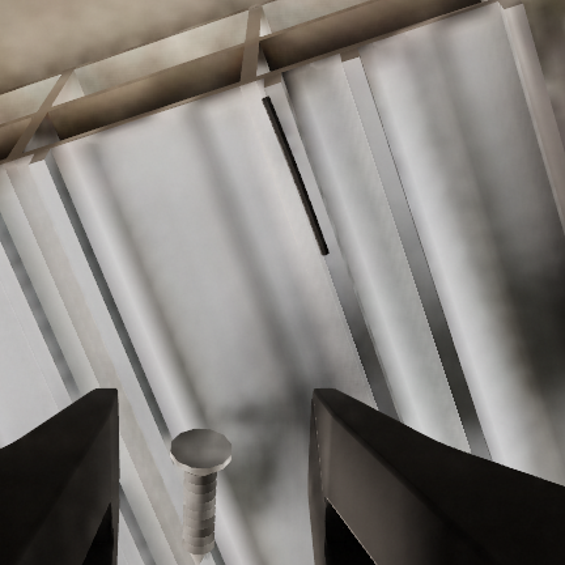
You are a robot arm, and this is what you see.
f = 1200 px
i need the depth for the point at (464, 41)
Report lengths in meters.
Roughly 0.131 m.
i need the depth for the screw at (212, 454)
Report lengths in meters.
Roughly 0.145 m.
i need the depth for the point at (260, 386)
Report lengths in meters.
Roughly 0.150 m.
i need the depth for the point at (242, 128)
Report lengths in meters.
Roughly 0.136 m.
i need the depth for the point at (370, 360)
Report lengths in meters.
Roughly 0.143 m.
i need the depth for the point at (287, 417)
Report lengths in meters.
Roughly 0.151 m.
